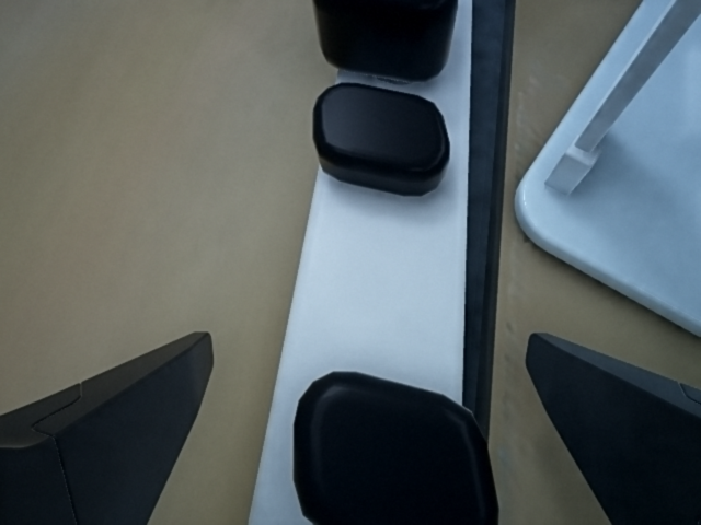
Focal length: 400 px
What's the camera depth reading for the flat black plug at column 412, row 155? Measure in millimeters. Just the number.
115
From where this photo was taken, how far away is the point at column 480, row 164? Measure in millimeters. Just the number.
170
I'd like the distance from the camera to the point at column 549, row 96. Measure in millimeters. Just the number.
181
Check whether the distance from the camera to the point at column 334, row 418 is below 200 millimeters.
Yes.
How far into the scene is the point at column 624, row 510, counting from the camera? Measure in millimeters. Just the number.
76
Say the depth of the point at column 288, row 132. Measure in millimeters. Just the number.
183
